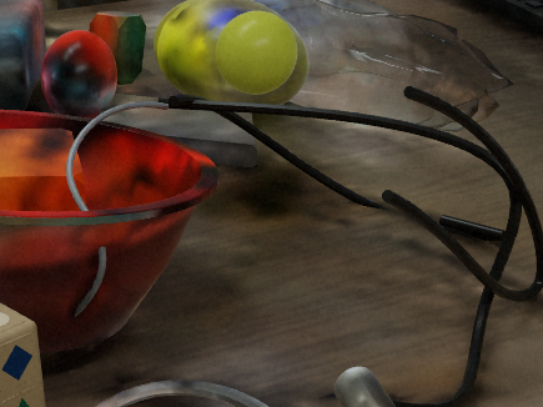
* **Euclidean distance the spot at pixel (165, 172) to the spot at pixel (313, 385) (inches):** 4.2
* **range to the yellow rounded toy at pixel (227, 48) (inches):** 27.8
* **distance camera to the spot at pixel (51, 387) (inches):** 19.7
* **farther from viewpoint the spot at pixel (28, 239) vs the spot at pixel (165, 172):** spot at pixel (165, 172)
